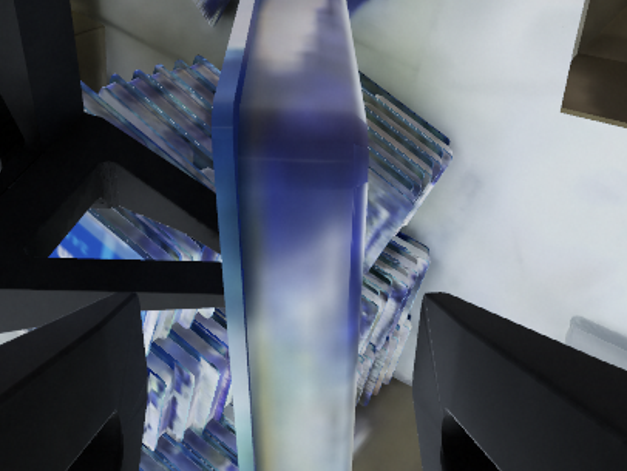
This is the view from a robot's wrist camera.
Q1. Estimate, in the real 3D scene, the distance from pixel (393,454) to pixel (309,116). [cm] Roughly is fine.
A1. around 51 centimetres

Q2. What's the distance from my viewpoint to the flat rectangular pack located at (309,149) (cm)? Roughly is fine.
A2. around 7 centimetres

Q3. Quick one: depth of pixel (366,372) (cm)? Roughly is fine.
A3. around 53 centimetres

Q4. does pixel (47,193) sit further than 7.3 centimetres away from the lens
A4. yep

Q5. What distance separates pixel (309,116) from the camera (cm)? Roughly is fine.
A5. around 7 centimetres

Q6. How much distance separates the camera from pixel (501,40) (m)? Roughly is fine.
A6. around 0.43 metres

